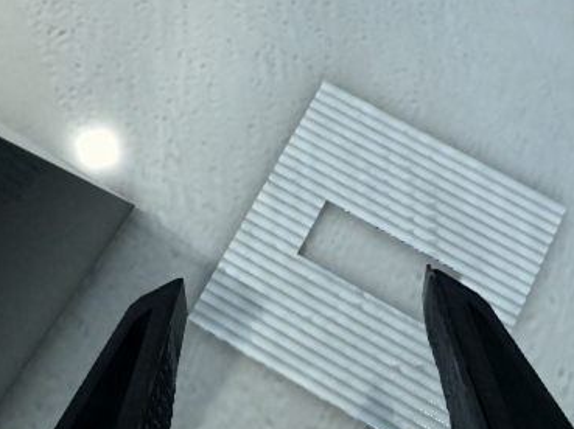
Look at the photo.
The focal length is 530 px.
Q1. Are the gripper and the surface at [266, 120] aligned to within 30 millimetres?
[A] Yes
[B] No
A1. B

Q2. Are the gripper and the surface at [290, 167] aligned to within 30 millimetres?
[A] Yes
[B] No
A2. B

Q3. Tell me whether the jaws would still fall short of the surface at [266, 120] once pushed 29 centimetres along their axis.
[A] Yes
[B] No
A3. B

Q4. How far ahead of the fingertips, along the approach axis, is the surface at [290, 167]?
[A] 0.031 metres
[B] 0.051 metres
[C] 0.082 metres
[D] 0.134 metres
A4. D

